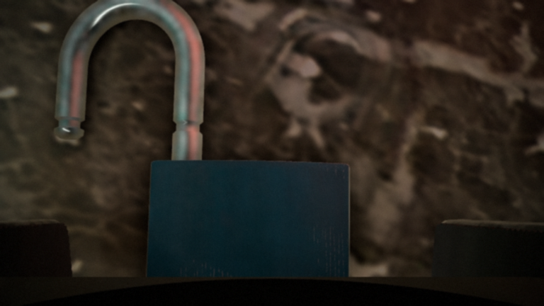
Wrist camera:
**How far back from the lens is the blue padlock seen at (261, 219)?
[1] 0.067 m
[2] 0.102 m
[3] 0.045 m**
2

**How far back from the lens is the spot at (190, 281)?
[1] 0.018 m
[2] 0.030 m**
1

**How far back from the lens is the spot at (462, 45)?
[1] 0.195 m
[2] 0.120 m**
2

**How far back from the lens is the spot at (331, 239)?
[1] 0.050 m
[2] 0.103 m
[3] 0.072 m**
2

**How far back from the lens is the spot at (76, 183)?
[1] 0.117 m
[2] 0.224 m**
1

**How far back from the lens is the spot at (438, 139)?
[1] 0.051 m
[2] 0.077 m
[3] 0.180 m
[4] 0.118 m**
4

